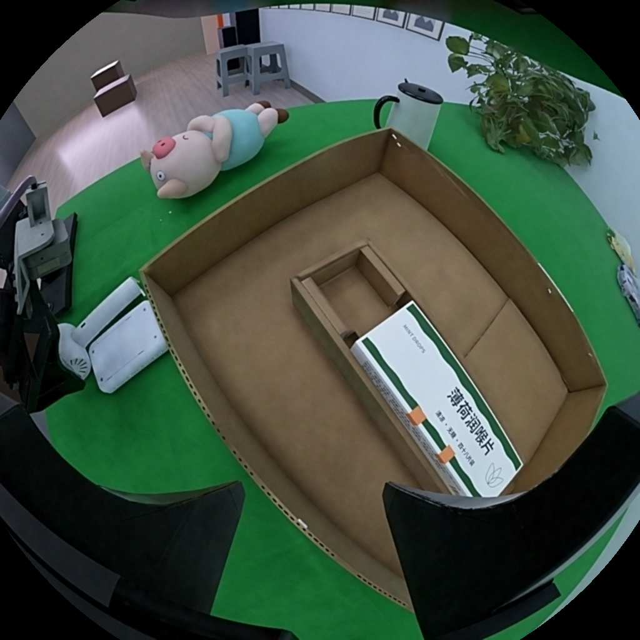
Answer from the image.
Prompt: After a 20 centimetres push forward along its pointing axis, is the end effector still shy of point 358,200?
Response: yes

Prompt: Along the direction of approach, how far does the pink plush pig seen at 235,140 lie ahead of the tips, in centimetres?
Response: 24.8 centimetres

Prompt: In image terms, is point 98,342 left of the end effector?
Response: yes

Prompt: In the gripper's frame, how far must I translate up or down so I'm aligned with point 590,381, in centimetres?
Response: down 2.7 centimetres

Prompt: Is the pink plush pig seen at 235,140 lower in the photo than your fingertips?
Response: no

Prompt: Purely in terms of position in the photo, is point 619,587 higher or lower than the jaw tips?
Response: lower

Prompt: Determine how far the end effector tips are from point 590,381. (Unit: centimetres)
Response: 36.1 centimetres

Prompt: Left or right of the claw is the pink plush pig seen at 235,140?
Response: left

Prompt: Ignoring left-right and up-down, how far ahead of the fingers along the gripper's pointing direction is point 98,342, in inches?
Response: 4.9 inches

